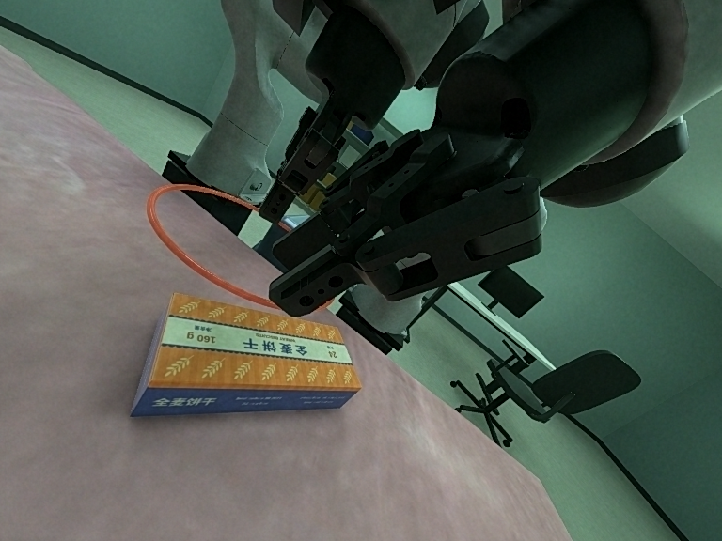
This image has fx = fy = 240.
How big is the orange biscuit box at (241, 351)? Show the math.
Real size ≈ 19.7 cm
Opposite edges: (147, 355), (345, 347)
Size in pixels = √((345 - 147)² + (355 - 347)²) = 198 px
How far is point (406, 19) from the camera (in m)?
0.160
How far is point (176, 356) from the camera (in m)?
0.176
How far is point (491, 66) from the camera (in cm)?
9.0
